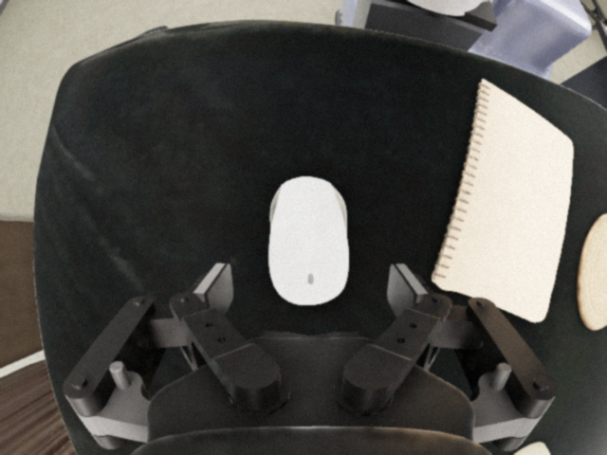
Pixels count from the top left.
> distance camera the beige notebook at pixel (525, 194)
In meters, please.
Around 0.218 m.
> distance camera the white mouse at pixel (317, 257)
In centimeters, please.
Around 19.7 cm.
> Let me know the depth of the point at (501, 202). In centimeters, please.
Around 21.8 cm.
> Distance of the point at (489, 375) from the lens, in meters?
Around 0.066 m.
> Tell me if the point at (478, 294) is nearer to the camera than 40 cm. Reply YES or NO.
YES.
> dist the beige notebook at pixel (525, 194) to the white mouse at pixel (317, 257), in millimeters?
Around 218 mm.
